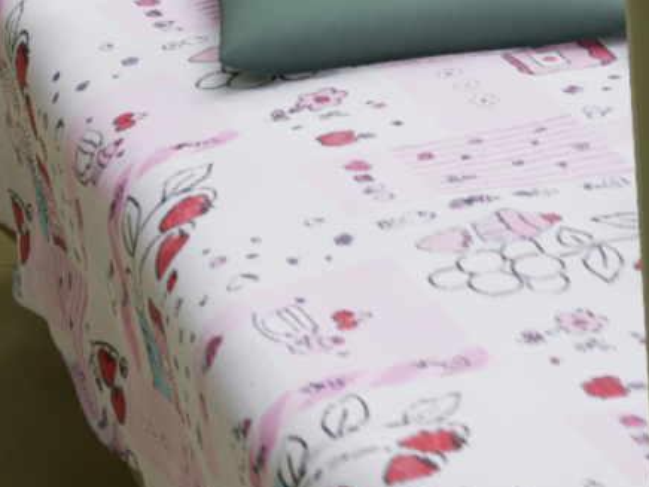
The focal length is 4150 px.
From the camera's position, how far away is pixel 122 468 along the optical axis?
296.4 centimetres

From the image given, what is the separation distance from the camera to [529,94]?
225.4 cm

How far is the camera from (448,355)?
196.7 centimetres

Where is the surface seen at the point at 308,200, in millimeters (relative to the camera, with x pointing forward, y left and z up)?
(2146, 8, 22)

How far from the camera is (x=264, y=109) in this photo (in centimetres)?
228.2

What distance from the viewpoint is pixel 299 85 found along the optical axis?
230.4cm

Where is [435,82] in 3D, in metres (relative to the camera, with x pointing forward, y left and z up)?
(2.278, -0.061, 0.088)

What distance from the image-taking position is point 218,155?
7.287ft

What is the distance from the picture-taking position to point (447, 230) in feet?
6.858

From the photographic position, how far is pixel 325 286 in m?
2.052

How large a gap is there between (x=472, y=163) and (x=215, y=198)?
13.6 centimetres

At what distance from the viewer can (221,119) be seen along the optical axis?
2280 millimetres

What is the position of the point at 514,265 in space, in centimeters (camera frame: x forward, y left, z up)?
(205.1, -9.4, -1.1)
